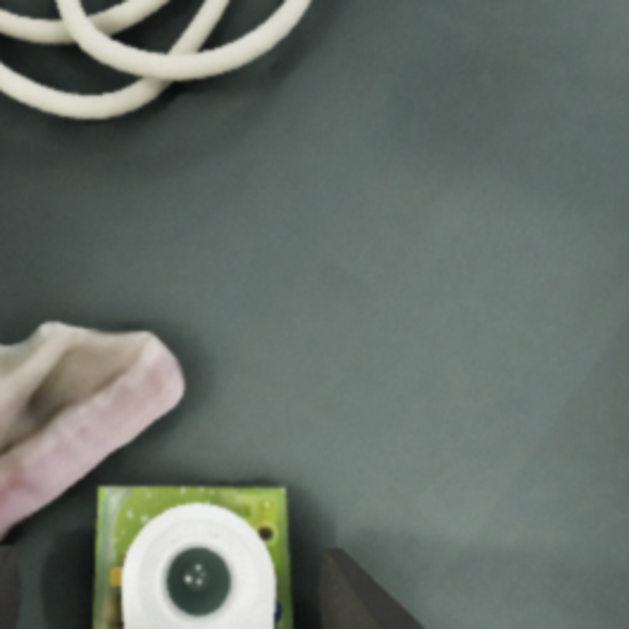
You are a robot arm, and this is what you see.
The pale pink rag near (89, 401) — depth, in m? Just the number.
0.099
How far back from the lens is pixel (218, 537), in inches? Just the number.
3.6
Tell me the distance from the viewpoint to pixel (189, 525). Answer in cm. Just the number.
9.0
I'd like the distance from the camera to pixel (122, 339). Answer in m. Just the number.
0.097
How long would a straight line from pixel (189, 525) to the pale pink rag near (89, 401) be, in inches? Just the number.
1.3
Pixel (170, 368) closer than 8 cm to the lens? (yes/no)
no
